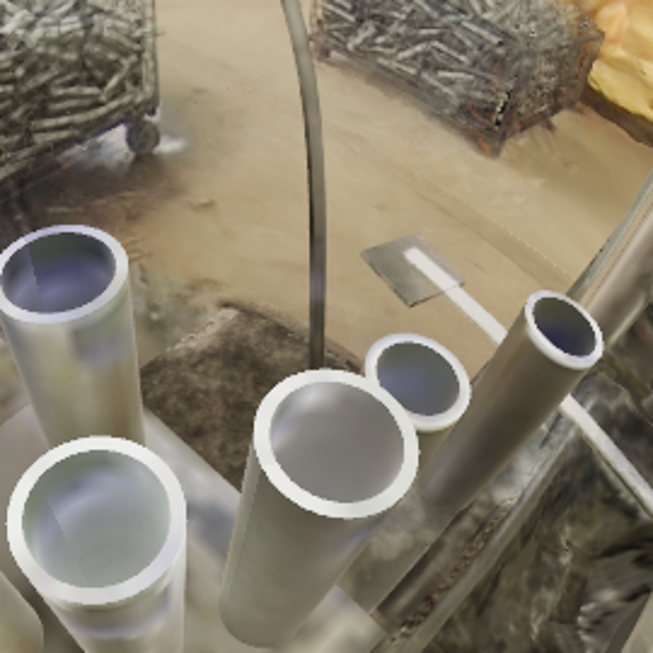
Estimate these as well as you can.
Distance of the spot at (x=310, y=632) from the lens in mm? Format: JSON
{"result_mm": 284}
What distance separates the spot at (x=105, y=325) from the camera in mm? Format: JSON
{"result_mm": 185}
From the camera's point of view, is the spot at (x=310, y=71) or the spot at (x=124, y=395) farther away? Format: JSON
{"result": "spot at (x=310, y=71)"}
